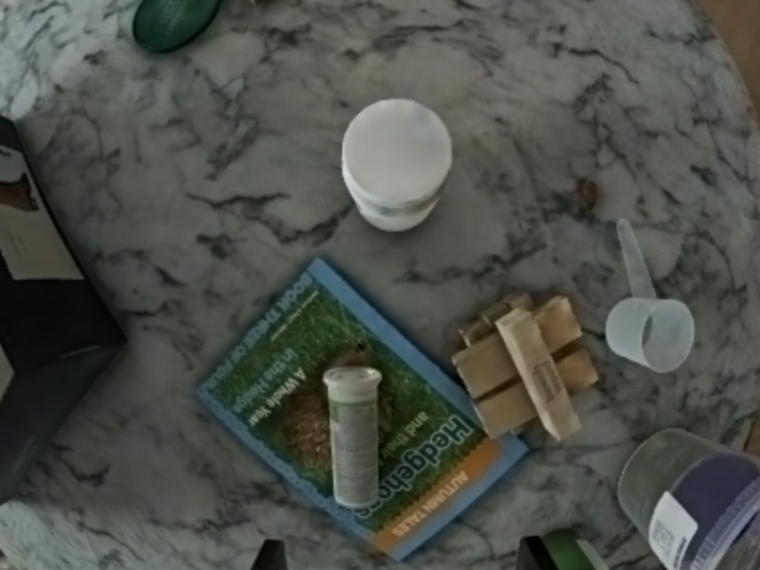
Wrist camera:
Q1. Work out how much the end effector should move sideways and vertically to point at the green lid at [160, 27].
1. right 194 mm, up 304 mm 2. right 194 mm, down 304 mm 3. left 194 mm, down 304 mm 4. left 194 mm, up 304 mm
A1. 4.

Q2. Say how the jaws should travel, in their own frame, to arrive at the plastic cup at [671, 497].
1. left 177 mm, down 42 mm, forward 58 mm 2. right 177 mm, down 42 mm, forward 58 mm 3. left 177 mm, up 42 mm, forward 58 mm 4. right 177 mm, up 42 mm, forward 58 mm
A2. 2.

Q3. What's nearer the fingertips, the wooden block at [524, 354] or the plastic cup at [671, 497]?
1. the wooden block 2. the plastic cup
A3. 1.

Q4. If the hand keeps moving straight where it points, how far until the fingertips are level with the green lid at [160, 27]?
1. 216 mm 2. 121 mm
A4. 2.

